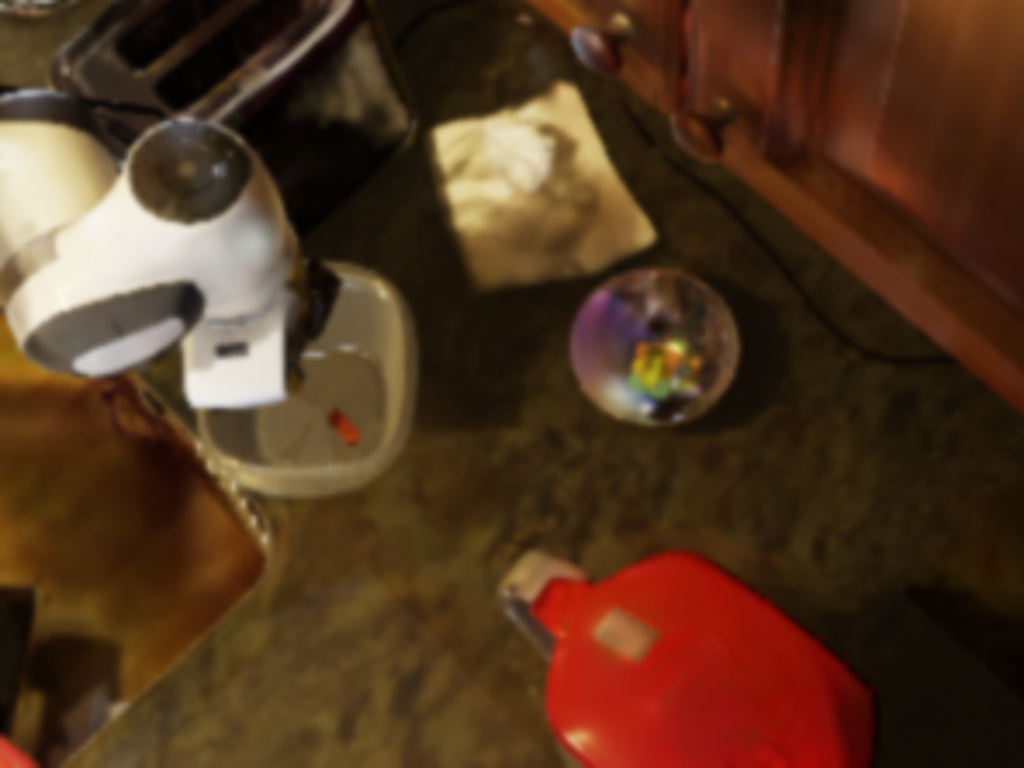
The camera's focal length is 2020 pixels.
> In the real world, how wide is the small metal bowl at (655, 309)? Measure in m.
0.12 meters.
> How far away from the viewer does the water filter pitcher at (520, 589) sit? Measure in m.
1.21 meters.
